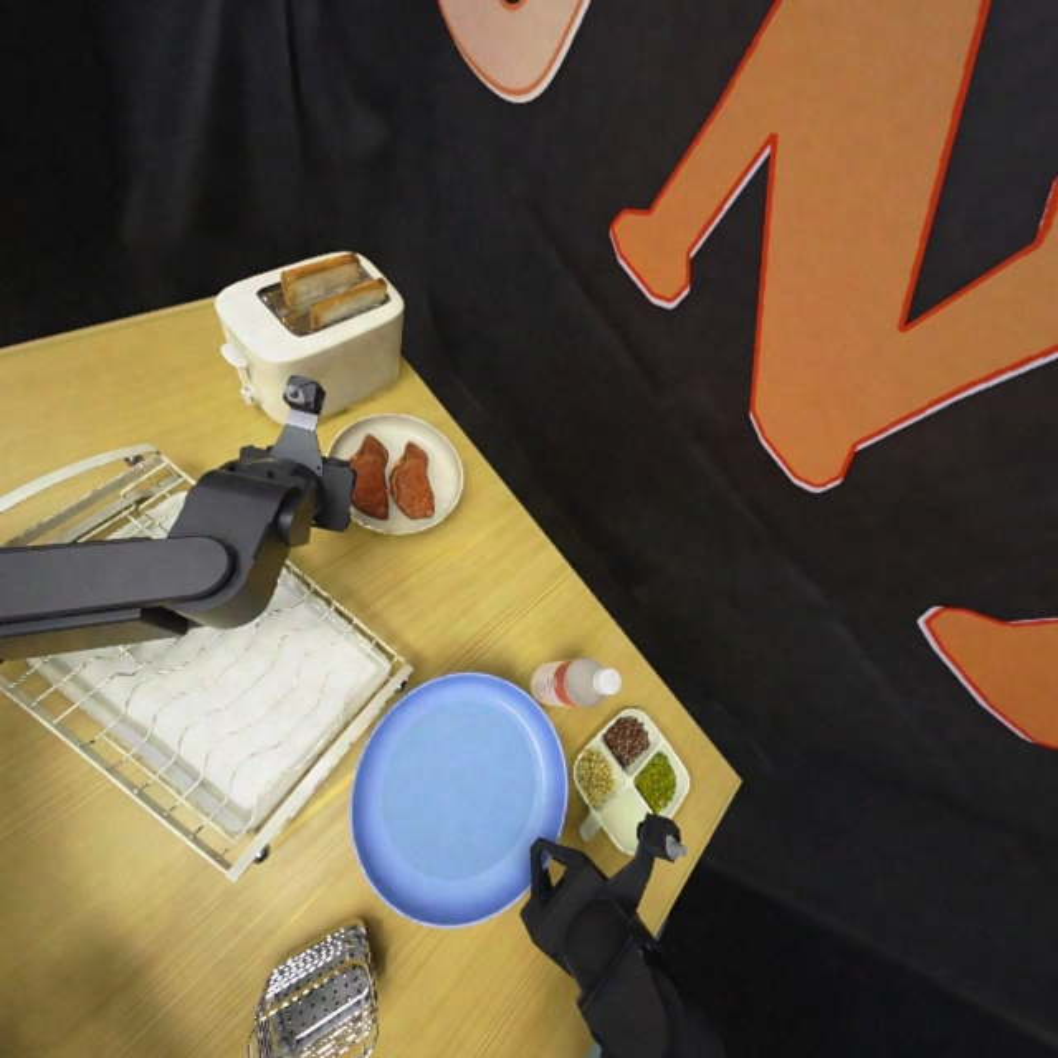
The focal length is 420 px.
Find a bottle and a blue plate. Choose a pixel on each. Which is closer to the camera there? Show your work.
Bottle: at (562, 691), depth: about 56.0 cm
Blue plate: at (465, 848), depth: about 42.0 cm
Compare the depths: 42.0 < 56.0
Closer: blue plate
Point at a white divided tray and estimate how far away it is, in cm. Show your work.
Location: (612, 819)
Edge pixels: (578, 831), (667, 742)
Apparent span = sqrt((667 - 578)^2 + (831 - 742)^2) = 126 px
True span: about 20.1 cm
Distance from the camera = focal length * true span / apparent span = 420 * 20.1 / 126 = 67.0 cm
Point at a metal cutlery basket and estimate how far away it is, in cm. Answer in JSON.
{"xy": [347, 977], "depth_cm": 47.7}
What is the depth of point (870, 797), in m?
0.652
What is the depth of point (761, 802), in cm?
87.9
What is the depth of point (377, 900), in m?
0.518
